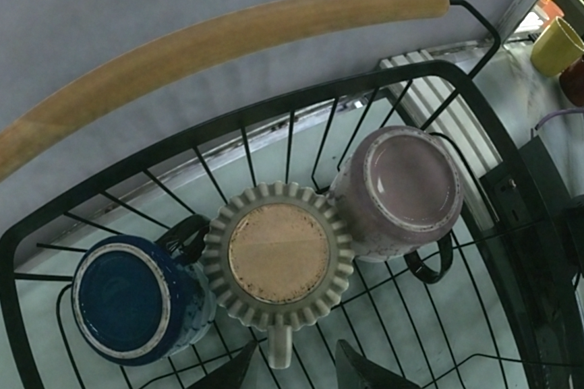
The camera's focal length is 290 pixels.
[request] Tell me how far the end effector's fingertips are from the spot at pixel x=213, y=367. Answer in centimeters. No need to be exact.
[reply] 12
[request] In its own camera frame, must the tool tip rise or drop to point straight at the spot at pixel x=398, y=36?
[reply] up
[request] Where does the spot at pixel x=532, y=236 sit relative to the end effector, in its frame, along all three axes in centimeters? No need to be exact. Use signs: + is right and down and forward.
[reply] [+28, -7, +7]
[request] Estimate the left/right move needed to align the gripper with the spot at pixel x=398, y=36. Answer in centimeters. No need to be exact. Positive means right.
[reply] +13
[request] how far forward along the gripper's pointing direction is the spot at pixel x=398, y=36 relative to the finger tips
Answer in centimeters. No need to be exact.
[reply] 10
